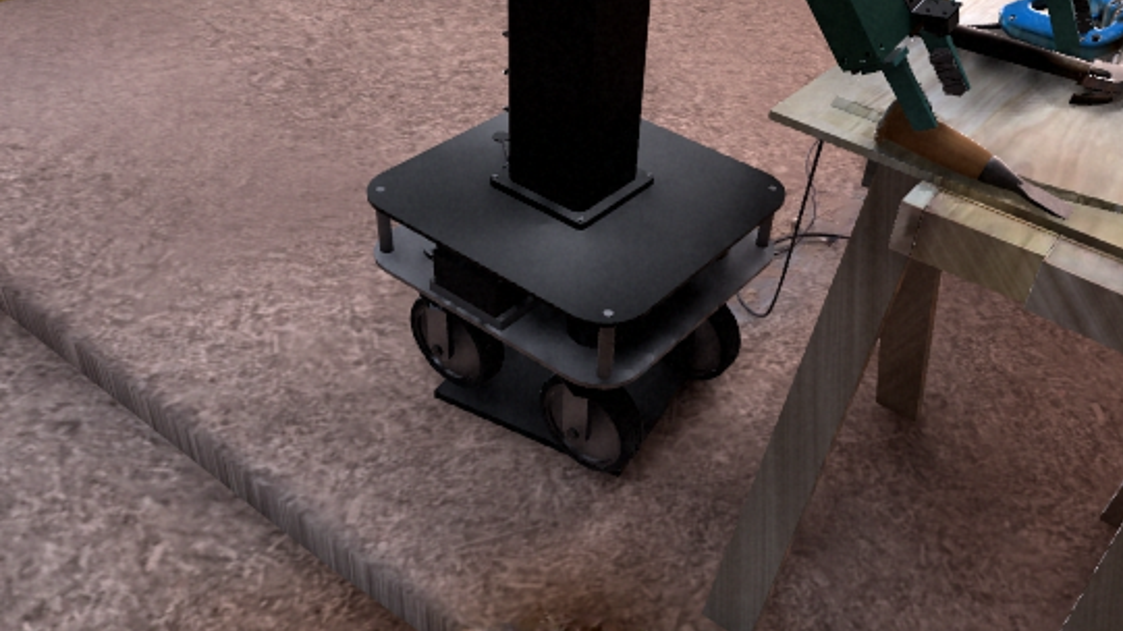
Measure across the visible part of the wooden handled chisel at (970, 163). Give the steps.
Real size ≈ 19.7 cm
Edge pixels: (880, 118), (1070, 213)
Size in the image = √((1070 - 880)² + (213 - 118)²) = 212 px
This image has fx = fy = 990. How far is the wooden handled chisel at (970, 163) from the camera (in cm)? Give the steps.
Depth = focal length × real size / size in the image = 990 × 19.7 / 212 = 92.0 cm
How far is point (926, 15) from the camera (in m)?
0.858
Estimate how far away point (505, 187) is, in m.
1.418
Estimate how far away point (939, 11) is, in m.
0.857
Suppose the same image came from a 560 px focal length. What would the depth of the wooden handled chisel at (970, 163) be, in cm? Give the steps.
Depth = focal length × real size / size in the image = 560 × 19.7 / 212 = 52.0 cm
